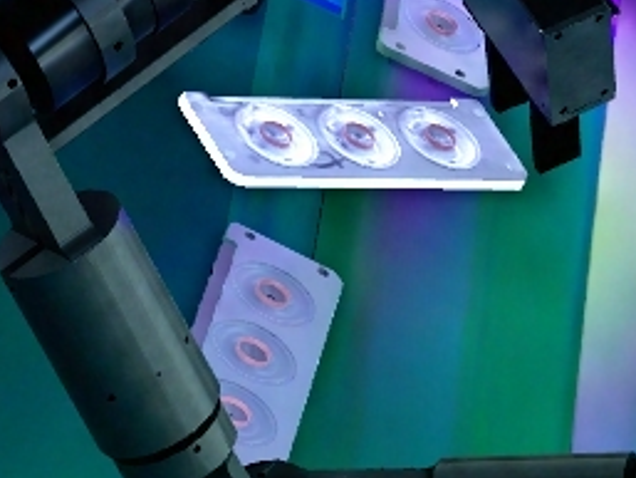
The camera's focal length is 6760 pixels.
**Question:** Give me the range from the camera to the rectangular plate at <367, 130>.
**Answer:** That's 4.03 meters.

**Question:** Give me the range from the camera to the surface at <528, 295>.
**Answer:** That's 3.99 meters.

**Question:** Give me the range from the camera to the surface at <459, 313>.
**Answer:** That's 3.95 meters.

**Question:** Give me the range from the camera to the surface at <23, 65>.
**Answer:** That's 3.13 meters.

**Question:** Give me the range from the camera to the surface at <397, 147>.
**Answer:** That's 4.04 meters.

